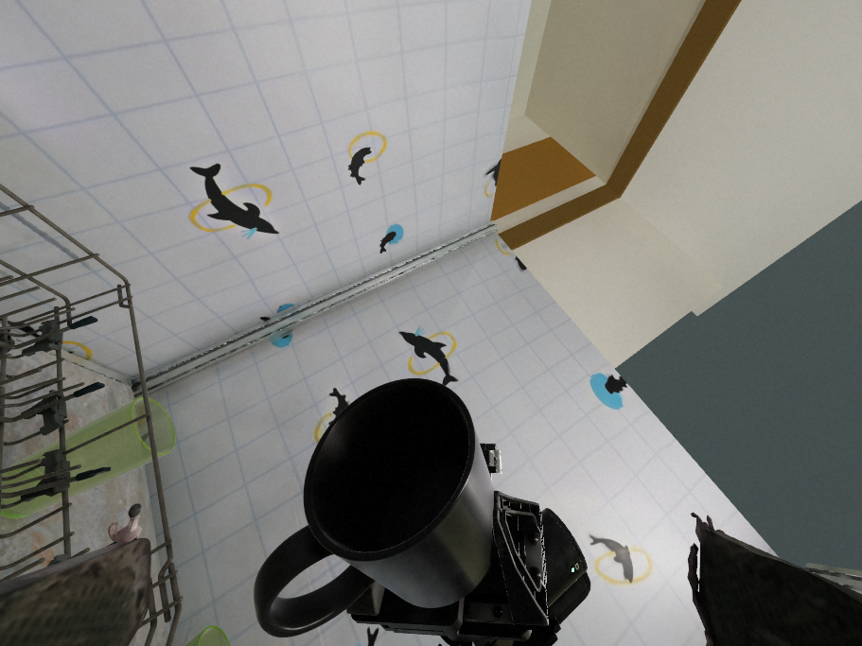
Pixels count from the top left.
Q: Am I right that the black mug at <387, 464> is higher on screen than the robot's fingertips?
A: yes
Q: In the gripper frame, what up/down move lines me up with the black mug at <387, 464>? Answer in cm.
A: down by 6.9 centimetres
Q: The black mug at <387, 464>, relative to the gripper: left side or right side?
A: left
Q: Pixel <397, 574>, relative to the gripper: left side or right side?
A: left
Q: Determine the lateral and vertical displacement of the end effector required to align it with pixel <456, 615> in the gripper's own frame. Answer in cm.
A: left by 0.1 centimetres and down by 15.5 centimetres
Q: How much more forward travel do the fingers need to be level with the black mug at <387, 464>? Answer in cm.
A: 15.9 centimetres
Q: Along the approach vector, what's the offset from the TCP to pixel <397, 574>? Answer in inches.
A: 3.1 inches
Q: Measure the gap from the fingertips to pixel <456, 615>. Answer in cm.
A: 21.3 centimetres
